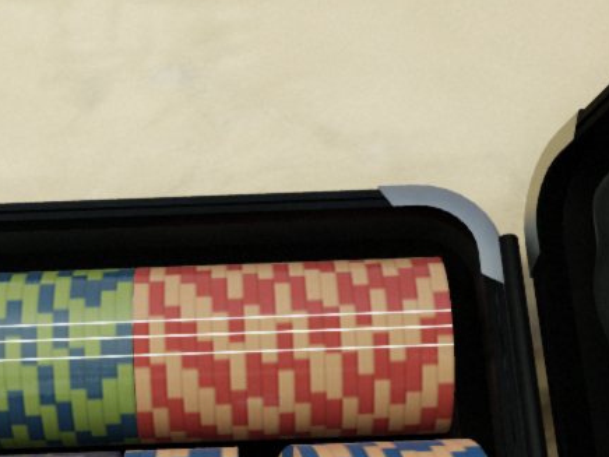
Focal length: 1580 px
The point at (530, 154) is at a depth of 0.406 meters.
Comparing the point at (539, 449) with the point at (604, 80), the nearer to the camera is the point at (539, 449).
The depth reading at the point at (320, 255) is 0.365 meters.
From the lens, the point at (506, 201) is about 0.399 meters away.
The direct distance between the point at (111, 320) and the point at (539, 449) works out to 0.092 meters.
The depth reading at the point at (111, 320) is 0.331 meters.
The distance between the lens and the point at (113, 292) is 0.336 meters.
